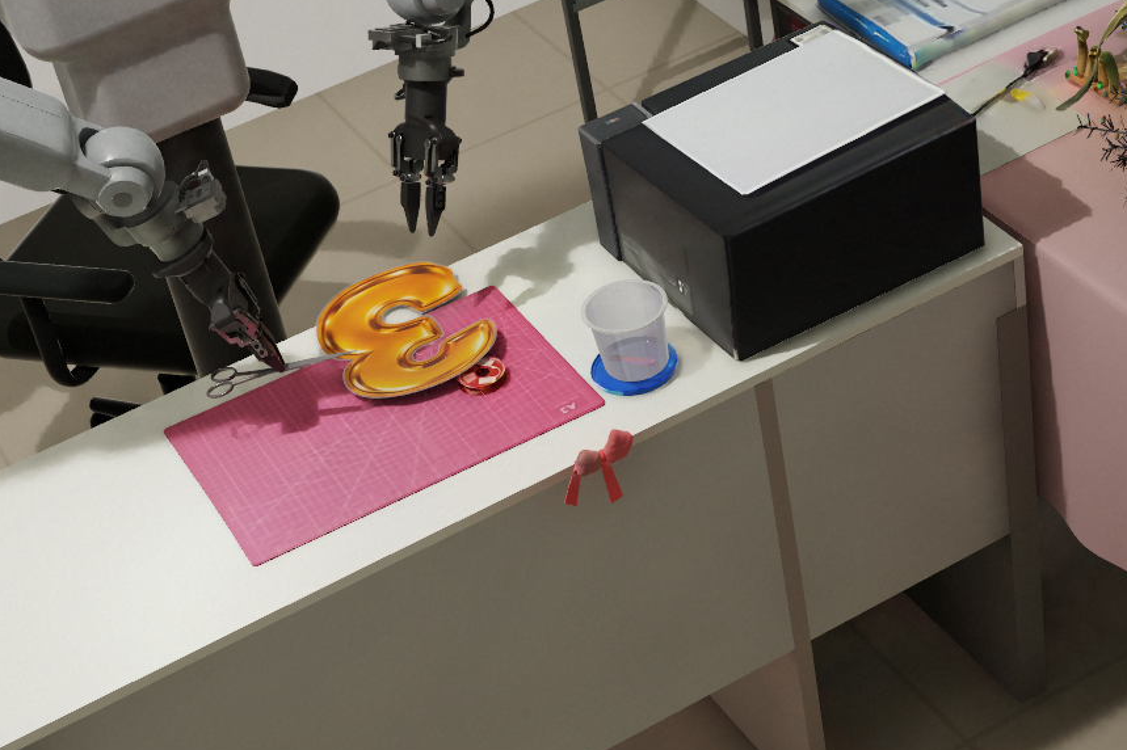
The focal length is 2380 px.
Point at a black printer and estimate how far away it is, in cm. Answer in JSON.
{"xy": [727, 270], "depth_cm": 269.9}
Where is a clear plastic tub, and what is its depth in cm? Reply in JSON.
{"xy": [631, 327], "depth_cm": 283.1}
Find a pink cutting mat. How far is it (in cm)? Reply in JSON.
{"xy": [354, 456], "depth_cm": 276.0}
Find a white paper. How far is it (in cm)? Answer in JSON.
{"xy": [818, 83], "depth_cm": 288.7}
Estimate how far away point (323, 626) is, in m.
2.624
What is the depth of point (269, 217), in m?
3.758
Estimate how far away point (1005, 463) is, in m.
3.062
